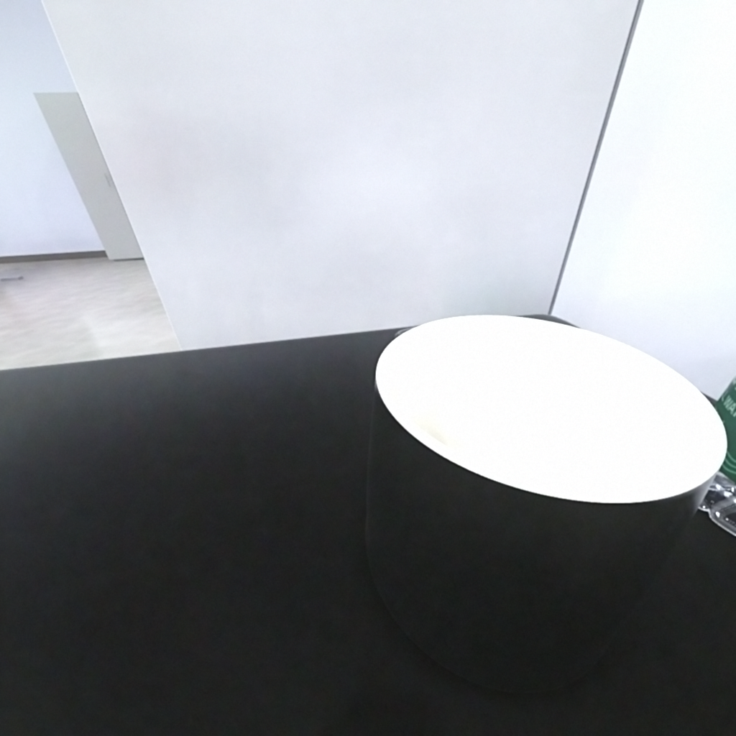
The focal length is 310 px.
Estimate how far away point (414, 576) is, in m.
0.084
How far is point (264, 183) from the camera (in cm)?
25.7
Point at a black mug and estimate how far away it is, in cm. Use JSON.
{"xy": [553, 505], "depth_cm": 5.5}
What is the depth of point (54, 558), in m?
0.137
